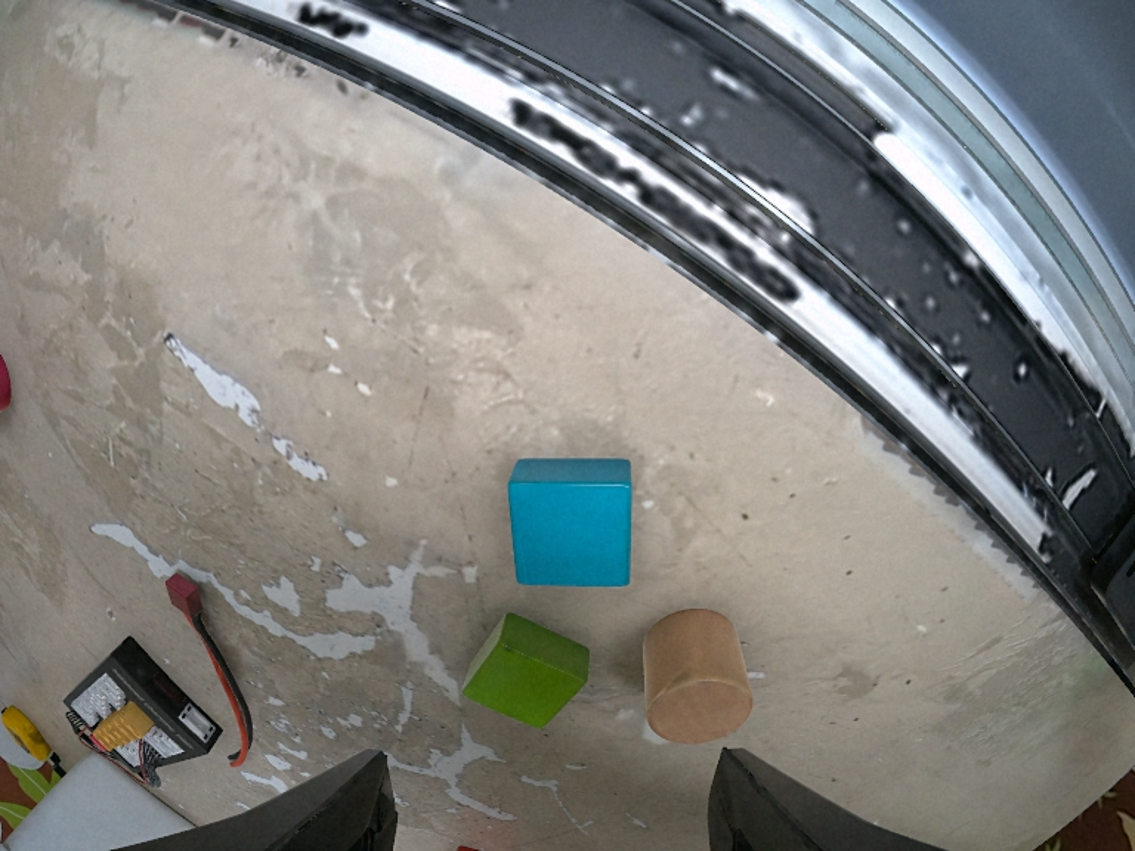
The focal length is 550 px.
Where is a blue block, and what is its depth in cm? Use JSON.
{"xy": [578, 550], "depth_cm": 13.0}
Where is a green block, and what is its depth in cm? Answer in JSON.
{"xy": [534, 661], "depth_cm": 14.4}
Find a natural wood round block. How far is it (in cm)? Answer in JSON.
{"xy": [698, 677], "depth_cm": 12.5}
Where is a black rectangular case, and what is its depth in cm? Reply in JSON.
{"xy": [118, 718], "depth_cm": 18.5}
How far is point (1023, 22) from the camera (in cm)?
8.1
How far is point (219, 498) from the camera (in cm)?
15.4
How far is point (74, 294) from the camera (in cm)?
13.3
